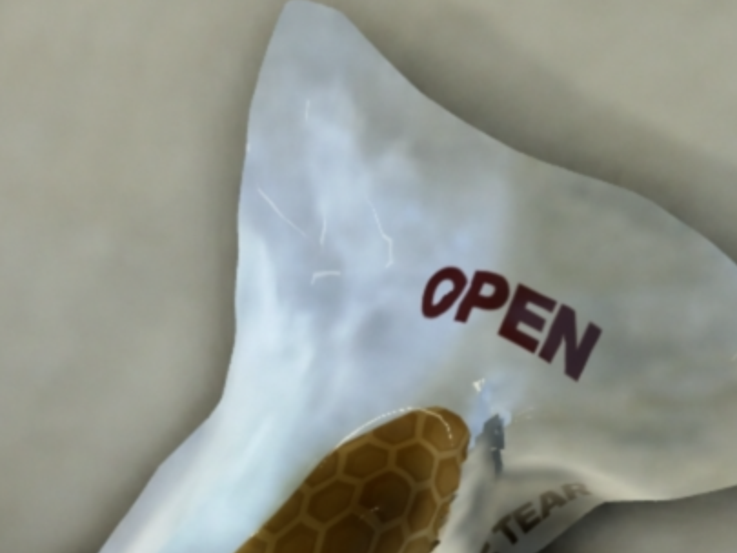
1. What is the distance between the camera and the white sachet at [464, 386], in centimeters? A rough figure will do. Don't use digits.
Eleven centimetres
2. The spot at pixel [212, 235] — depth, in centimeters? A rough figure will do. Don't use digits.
Fifteen centimetres
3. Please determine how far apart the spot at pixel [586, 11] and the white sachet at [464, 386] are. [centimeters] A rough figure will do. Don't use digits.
Five centimetres
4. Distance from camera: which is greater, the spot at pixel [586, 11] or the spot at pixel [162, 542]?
The spot at pixel [586, 11]
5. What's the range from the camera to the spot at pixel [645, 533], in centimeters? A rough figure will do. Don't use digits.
Fourteen centimetres
